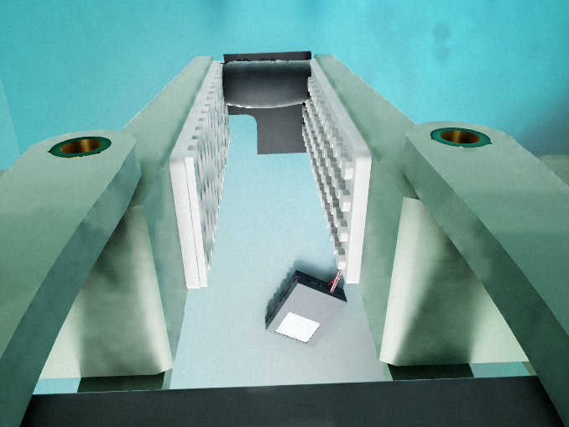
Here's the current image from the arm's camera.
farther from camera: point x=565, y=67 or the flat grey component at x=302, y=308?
the flat grey component at x=302, y=308
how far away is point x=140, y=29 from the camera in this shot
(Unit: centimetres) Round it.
14 cm
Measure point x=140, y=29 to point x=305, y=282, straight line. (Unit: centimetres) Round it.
11 cm
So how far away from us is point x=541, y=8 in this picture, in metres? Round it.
0.15 m
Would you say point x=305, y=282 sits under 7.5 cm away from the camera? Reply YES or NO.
NO
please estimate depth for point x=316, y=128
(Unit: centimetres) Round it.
9 cm
